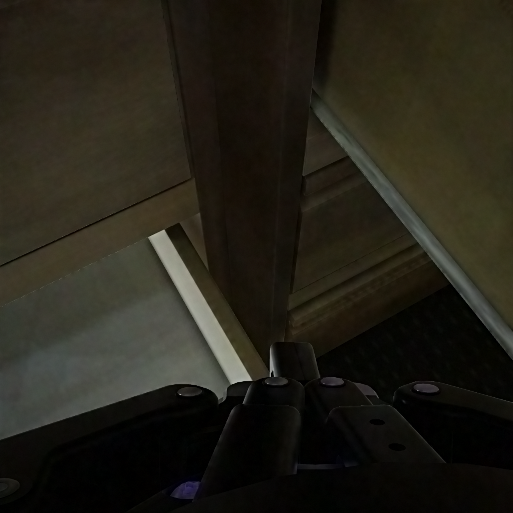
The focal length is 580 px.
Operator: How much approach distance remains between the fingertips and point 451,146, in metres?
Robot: 0.119 m
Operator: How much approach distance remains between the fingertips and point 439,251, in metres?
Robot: 0.158 m
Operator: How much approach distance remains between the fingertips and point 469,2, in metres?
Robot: 0.074 m
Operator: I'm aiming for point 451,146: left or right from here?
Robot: right
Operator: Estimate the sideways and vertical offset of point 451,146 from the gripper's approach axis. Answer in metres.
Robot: 0.083 m to the right, then 0.074 m up
